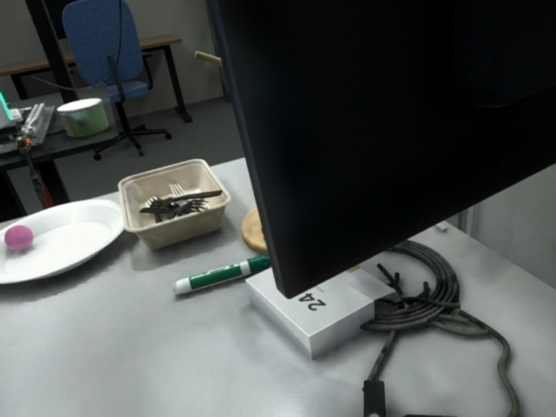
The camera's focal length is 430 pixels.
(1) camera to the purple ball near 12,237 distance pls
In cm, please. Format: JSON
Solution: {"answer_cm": 64.9}
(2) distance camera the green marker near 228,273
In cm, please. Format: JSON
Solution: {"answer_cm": 52.0}
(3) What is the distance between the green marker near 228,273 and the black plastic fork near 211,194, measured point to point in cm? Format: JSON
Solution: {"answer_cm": 14.8}
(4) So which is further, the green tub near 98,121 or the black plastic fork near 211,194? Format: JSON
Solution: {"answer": "green tub"}
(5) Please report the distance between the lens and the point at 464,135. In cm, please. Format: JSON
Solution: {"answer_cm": 27.2}
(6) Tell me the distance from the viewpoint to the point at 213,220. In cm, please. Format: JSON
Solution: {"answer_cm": 62.4}
